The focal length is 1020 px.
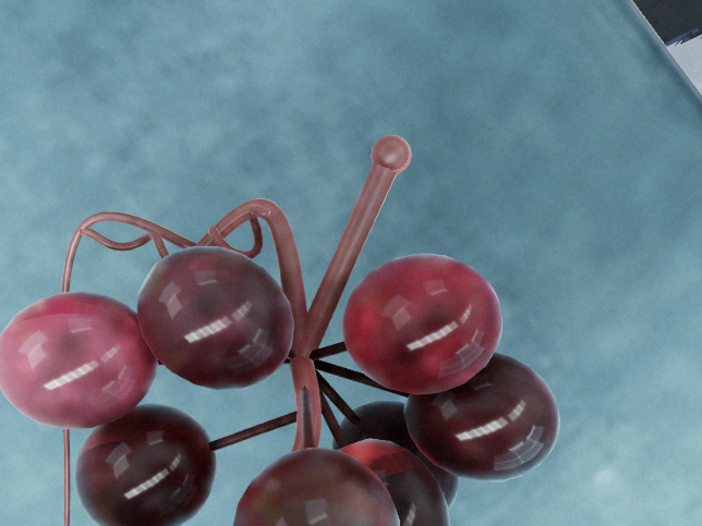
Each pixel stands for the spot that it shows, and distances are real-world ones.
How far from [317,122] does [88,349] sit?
0.400 feet

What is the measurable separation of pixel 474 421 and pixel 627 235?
0.407 ft

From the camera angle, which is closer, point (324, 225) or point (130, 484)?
point (130, 484)

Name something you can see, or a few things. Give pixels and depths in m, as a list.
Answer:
- red grapes (154, 462): 0.138 m

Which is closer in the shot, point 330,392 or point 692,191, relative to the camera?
point 330,392

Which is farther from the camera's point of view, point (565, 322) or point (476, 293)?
point (565, 322)

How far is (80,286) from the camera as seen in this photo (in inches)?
9.37

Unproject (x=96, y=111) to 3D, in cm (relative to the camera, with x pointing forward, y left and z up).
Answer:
(23.7, 6.0, 3.6)

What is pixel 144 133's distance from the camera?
0.783 feet

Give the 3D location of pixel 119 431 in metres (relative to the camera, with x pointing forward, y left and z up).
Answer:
(0.141, 0.033, -0.024)

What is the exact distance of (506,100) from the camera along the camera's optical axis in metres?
0.246

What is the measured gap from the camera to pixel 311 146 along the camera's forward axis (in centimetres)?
24.2

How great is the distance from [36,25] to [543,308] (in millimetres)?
138

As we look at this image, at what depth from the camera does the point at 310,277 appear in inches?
9.56

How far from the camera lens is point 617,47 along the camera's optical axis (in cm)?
24.8

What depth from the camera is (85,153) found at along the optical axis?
0.237 meters

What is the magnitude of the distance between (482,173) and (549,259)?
2.6 cm

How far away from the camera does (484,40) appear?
245 millimetres
